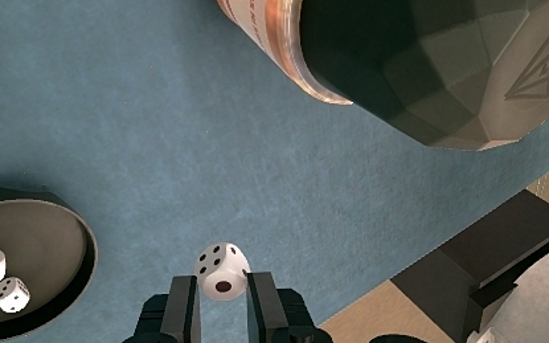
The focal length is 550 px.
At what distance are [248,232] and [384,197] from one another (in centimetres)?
11.5

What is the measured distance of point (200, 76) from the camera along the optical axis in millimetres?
261

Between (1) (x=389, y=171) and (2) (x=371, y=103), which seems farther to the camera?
(1) (x=389, y=171)

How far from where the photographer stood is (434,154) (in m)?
0.410

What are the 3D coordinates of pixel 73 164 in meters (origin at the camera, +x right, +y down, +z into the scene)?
(-0.093, -0.003, 0.248)

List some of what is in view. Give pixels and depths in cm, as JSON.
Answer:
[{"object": "black dome container", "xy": [413, 12], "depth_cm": 15.2}, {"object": "white die", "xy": [218, 262], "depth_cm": 14.6}]

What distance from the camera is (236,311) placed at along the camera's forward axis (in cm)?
37.9

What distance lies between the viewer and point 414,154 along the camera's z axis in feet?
1.298

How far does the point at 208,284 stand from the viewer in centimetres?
14.7

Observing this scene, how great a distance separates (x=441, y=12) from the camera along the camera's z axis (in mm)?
149

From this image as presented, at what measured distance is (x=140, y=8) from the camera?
0.227 metres

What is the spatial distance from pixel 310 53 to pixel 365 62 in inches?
1.16

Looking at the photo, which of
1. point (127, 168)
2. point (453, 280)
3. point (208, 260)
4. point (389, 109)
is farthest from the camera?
point (453, 280)

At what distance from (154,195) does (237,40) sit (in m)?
0.090

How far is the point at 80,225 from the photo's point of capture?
25.9 cm

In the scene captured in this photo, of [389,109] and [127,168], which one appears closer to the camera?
[389,109]

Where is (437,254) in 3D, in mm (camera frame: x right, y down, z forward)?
(180, 93, 635)

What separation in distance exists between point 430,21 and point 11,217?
189 millimetres
